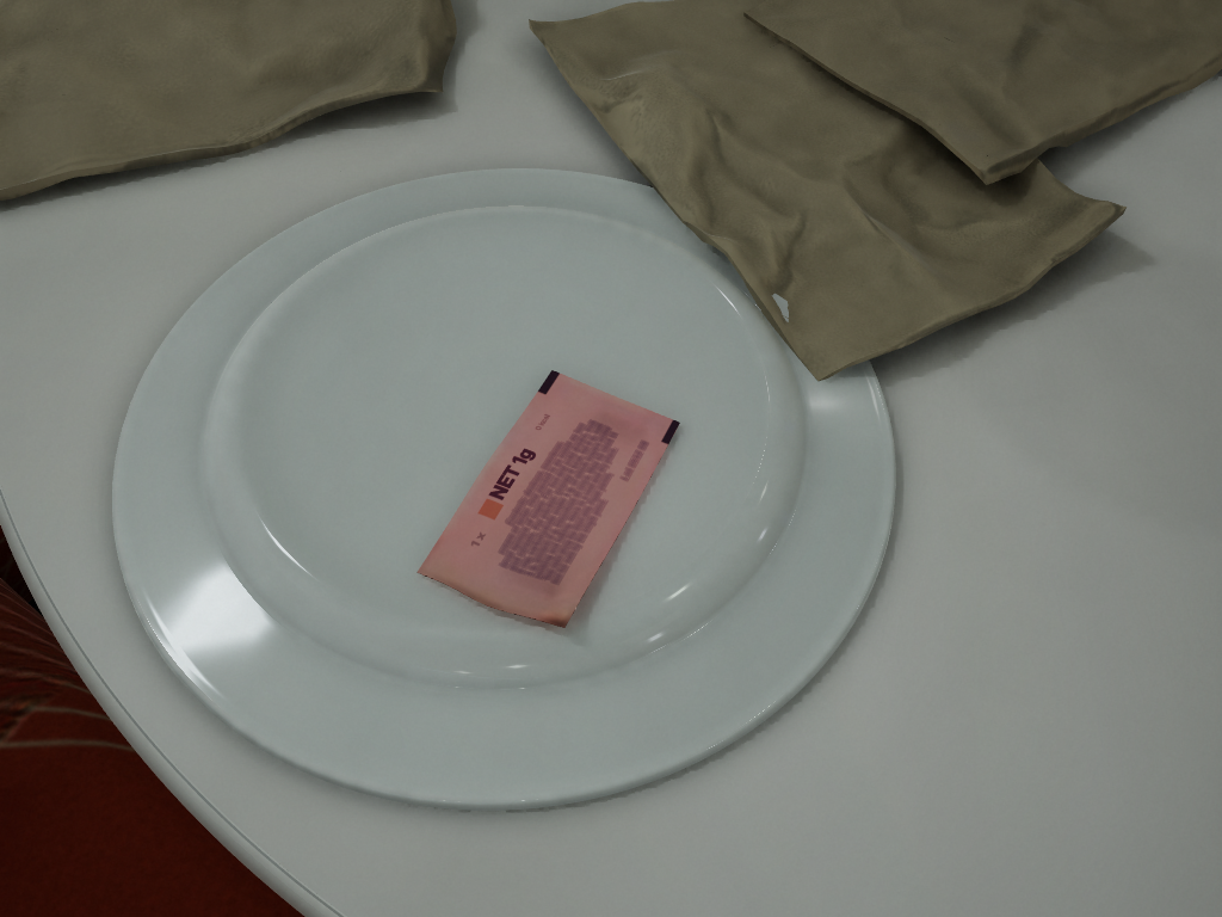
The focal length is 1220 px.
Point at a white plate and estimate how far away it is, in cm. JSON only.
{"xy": [289, 551], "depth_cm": 26.6}
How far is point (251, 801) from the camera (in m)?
0.250
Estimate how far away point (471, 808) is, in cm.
24.8
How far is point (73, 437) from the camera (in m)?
0.303
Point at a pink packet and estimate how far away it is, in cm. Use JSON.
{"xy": [545, 478], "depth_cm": 27.4}
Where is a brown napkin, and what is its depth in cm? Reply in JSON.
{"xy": [704, 103], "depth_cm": 35.9}
